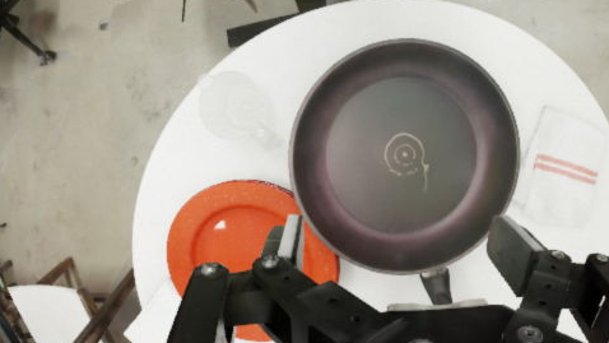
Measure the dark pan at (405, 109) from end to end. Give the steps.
Real size ≈ 31.7 cm
Opposite edges: (350, 262), (458, 50)
Size in the image = sqrt((458 - 350)^2 + (262 - 50)^2) = 238 px
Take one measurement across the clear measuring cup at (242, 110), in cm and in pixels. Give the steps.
Real size ≈ 8.6 cm
Opposite edges: (207, 128), (267, 99)
Size in the image = sqrt((267 - 207)^2 + (128 - 99)^2) = 67 px
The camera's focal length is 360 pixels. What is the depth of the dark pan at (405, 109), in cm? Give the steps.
Depth = focal length * real size / size in the image = 360 * 31.7 / 238 = 47.9 cm
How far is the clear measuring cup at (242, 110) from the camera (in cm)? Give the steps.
Depth = focal length * real size / size in the image = 360 * 8.6 / 67 = 46.2 cm
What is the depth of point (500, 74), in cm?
49.8
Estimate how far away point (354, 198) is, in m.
0.503
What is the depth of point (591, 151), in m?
0.495
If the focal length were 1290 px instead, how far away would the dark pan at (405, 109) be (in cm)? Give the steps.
Depth = focal length * real size / size in the image = 1290 * 31.7 / 238 = 171.8 cm
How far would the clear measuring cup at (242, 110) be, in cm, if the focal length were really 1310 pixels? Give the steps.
Depth = focal length * real size / size in the image = 1310 * 8.6 / 67 = 168.1 cm
